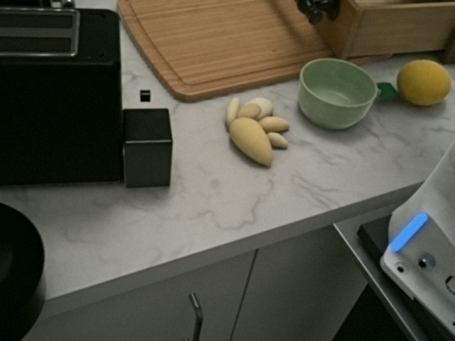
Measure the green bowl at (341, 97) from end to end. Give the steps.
Physical size: about 10.9 cm
Edge pixels: (298, 88), (374, 99)
Size in the image = sqrt((374 - 298)^2 + (99 - 88)^2) = 77 px
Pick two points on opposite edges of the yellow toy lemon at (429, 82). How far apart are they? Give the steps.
Physical size: about 8.5 cm
Edge pixels: (396, 82), (451, 82)
Size in the image = 451 - 396 = 55 px
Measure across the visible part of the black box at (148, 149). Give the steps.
Physical size: about 9.8 cm
Edge pixels: (147, 108), (149, 187)
Size in the image = sqrt((149 - 147)^2 + (187 - 108)^2) = 79 px
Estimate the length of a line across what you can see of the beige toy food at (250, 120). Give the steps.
Physical size: about 9.7 cm
Edge pixels: (230, 100), (276, 146)
Size in the image = sqrt((276 - 230)^2 + (146 - 100)^2) = 65 px
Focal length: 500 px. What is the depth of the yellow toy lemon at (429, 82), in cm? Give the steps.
Depth = focal length * physical size / size in the image = 500 * 8.5 / 55 = 77.3 cm
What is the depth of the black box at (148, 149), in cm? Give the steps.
Depth = focal length * physical size / size in the image = 500 * 9.8 / 79 = 62.0 cm
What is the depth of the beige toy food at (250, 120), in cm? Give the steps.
Depth = focal length * physical size / size in the image = 500 * 9.7 / 65 = 74.6 cm
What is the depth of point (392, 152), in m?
0.733
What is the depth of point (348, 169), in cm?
69.7
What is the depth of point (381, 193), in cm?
67.4
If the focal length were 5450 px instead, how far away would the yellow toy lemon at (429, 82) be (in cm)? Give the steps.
Depth = focal length * physical size / size in the image = 5450 * 8.5 / 55 = 842.3 cm
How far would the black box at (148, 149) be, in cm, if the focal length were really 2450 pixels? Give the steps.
Depth = focal length * physical size / size in the image = 2450 * 9.8 / 79 = 303.9 cm
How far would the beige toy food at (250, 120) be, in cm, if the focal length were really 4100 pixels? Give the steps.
Depth = focal length * physical size / size in the image = 4100 * 9.7 / 65 = 611.8 cm
